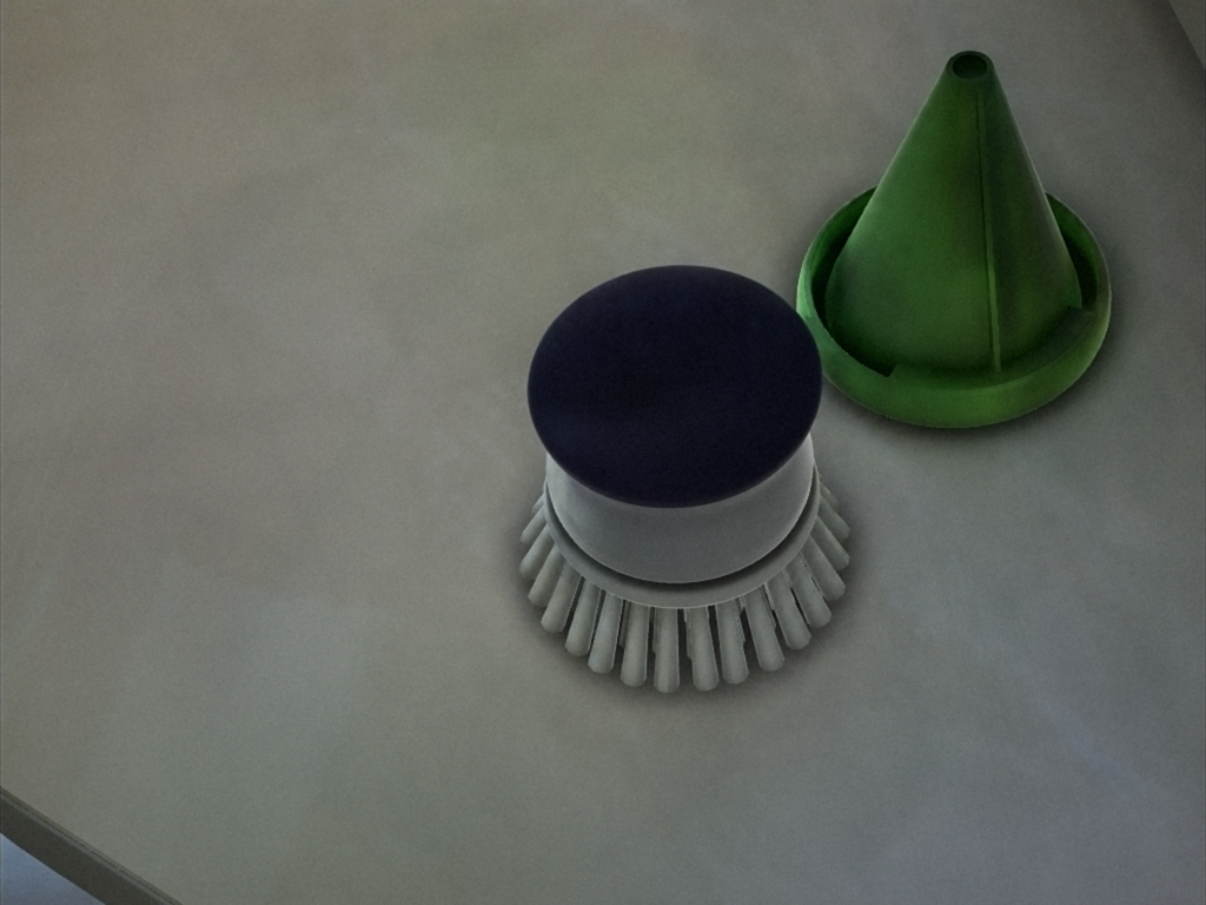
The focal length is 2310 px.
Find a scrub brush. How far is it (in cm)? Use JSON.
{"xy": [677, 398], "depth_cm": 43.8}
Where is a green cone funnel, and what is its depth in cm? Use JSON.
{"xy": [1021, 279], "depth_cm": 50.7}
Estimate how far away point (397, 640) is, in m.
0.500
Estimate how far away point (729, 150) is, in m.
0.578
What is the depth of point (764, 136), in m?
0.580
